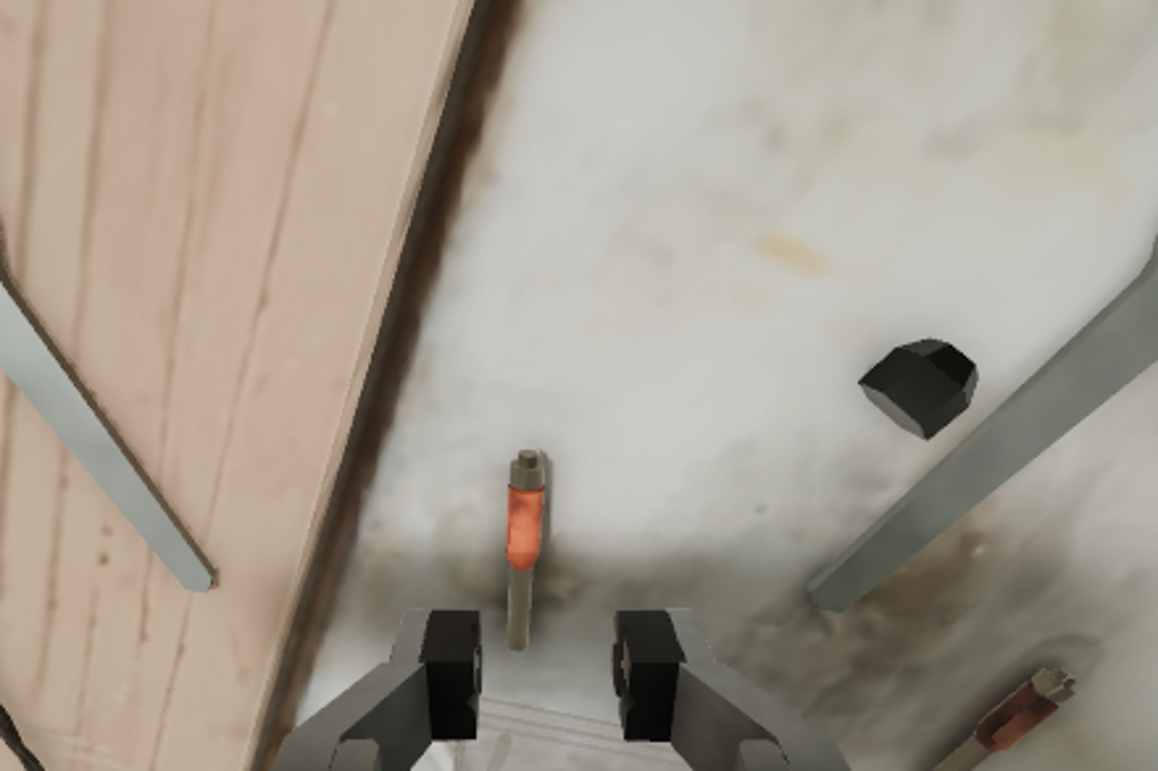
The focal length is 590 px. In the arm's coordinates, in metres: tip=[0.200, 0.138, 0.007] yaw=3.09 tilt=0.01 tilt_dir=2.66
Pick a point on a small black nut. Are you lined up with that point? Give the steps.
Small black nut: pixel (935, 390)
Spot straight below the gripper: (540, 542)
Error right in the picture ≈ 0.084 m
Error up in the picture ≈ 0.045 m
Picture right, in the arm's axes = (cos(yaw), sin(yaw)) = (cos(3.09), sin(3.09)) = (-0.999, 0.052)
Picture up, in the arm's axes = (-sin(yaw), cos(yaw)) = (-0.052, -0.999)
Move = error right × picture right + error up × picture up = 0.084 × (-0.999, 0.052) + 0.045 × (-0.052, -0.999) = (-0.086, -0.041) m
New position = tip + move = (0.200, 0.138) + (-0.086, -0.041) = (0.114, 0.097) m
Length of the move = √((-0.086)² + (-0.041)²) = 0.095 m
Lined up (within 0.02 m)? 0.095 ≥ 0.02, so no
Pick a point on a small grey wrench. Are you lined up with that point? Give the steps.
Small grey wrench: pixel (43, 374)
Spot straight below the gripper: (540, 542)
Error right in the picture ≈ -0.104 m
Error up in the picture ≈ 0.049 m
Picture right, in the arm's axes = (cos(yaw), sin(yaw)) = (cos(3.09), sin(3.09)) = (-0.999, 0.052)
Picture up, in the arm's axes = (-sin(yaw), cos(yaw)) = (-0.052, -0.999)
Move = error right × picture right + error up × picture up = -0.104 × (-0.999, 0.052) + 0.049 × (-0.052, -0.999) = (0.101, -0.054) m
New position = tip + move = (0.200, 0.138) + (0.101, -0.054) = (0.301, 0.084) m
Length of the move = √(0.101² + (-0.054)²) = 0.115 m
Lined up (within 0.02 m)? 0.115 ≥ 0.02, so no
